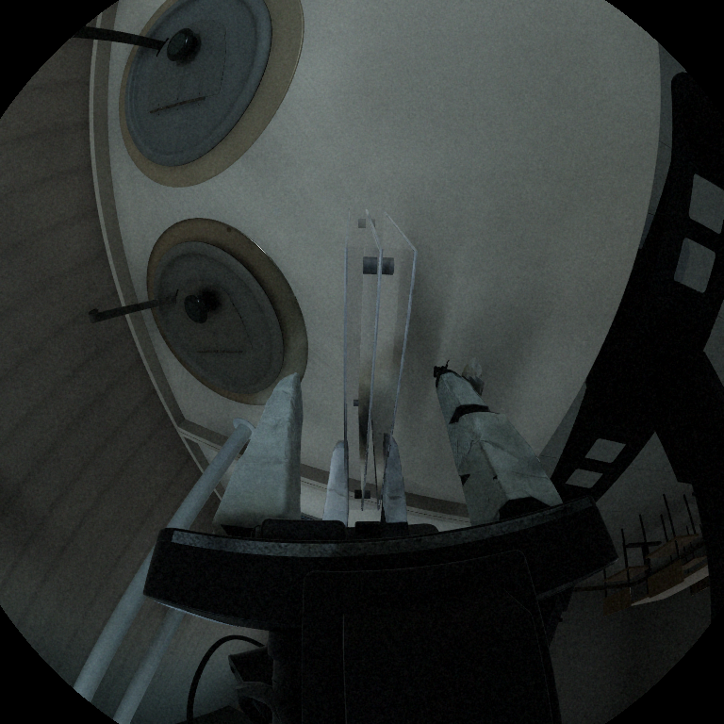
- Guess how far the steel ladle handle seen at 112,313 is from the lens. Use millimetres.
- The camera is separated from the steel ladle handle seen at 112,313 by 314 mm.
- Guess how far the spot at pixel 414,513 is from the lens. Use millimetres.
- The camera is separated from the spot at pixel 414,513 by 486 mm.
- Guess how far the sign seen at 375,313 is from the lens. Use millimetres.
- The camera is separated from the sign seen at 375,313 by 99 mm.
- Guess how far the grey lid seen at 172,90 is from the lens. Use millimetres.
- The camera is separated from the grey lid seen at 172,90 by 196 mm.
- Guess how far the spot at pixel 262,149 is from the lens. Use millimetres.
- The camera is separated from the spot at pixel 262,149 by 236 mm.
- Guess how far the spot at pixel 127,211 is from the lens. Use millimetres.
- The camera is separated from the spot at pixel 127,211 by 317 mm.
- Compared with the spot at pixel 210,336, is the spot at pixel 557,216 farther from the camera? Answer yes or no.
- No.
